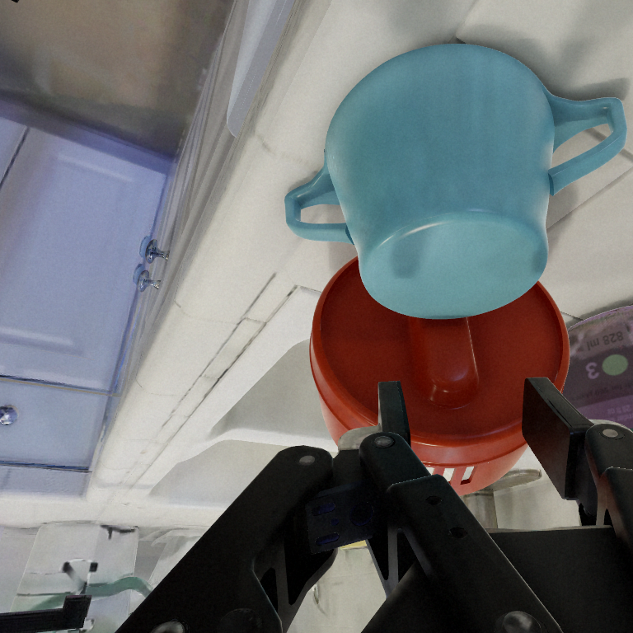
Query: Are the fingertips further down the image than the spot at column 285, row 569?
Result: no
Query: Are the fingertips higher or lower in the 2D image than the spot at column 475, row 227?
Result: lower
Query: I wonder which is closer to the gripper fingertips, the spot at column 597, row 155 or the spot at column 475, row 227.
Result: spot at column 475, row 227
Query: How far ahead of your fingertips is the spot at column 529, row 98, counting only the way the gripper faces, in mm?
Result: 38
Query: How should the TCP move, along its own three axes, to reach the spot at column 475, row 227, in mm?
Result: right by 3, then up by 58, then forward by 6
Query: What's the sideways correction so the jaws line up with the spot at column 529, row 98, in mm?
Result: right by 27
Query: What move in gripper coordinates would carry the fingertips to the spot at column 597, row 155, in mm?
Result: right by 53, then up by 82, then forward by 36
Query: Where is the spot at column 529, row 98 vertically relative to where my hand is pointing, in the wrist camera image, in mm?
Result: up by 101
